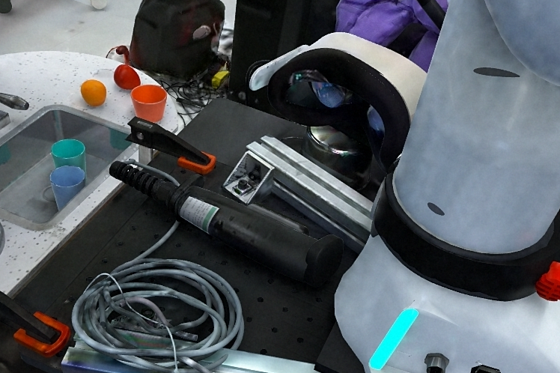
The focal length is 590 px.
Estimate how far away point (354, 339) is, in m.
0.472
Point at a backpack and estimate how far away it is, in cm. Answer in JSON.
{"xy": [189, 43], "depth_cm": 195.1}
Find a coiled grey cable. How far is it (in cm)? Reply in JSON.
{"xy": [132, 268], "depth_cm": 52.3}
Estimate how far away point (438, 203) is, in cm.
36.9
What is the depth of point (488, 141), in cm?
33.1
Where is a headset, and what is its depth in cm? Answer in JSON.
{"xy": [369, 88], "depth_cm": 60.2}
